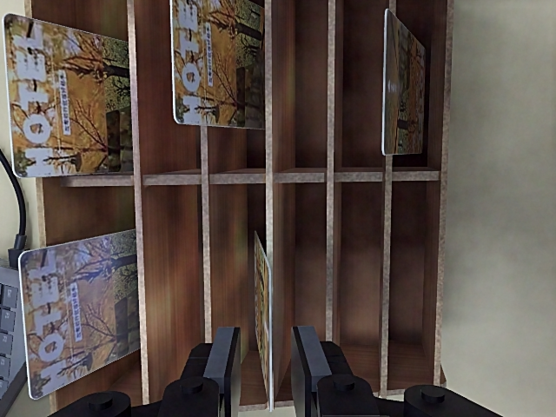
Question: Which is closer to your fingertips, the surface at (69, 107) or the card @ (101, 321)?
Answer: My pick is the card @ (101, 321).

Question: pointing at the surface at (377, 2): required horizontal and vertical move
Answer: Move the gripper 5.8 centimeters to the right and 13.9 centimeters up.

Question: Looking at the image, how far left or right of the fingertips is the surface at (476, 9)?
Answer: 12.1 centimeters to the right, approximately.

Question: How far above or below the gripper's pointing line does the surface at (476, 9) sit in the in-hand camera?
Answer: It's 14.3 centimeters up.

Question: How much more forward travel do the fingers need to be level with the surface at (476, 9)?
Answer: 14.2 centimeters in the pointing direction.

